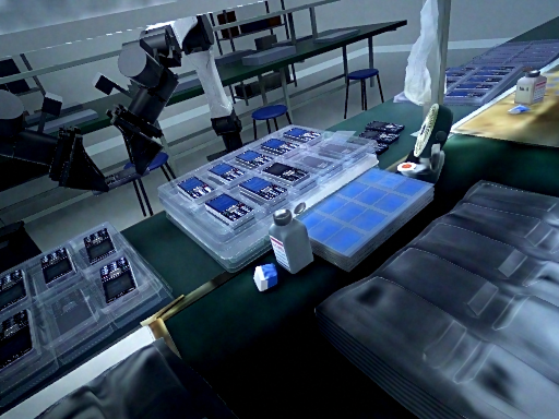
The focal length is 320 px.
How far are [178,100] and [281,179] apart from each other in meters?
2.100

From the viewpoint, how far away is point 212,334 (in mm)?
494

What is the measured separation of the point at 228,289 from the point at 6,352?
0.334 metres

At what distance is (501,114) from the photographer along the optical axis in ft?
3.104

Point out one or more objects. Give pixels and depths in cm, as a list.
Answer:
- desk fan (425, 151): 67.9 cm
- flat cardboard sheet (480, 126): 90.5 cm
- clear tray (316, 157): 77.0 cm

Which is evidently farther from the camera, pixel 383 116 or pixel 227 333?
pixel 383 116

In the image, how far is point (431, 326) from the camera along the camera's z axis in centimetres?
37.3

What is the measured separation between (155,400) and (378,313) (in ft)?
0.885

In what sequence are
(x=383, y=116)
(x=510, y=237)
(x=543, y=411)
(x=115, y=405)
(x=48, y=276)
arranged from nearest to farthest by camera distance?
(x=543, y=411) → (x=115, y=405) → (x=510, y=237) → (x=48, y=276) → (x=383, y=116)

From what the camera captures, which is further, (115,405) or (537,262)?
(537,262)

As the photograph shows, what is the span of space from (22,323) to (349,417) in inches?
20.50

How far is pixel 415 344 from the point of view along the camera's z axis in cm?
35.9

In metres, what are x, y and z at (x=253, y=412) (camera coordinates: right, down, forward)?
(-0.031, 0.246, 0.384)

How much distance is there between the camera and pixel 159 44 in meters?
0.624

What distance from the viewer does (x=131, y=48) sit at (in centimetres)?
56.0

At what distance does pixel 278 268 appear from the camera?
1.929 ft

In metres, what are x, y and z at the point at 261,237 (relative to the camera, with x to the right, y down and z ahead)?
(-0.034, 0.053, 0.609)

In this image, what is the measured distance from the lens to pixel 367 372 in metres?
0.390
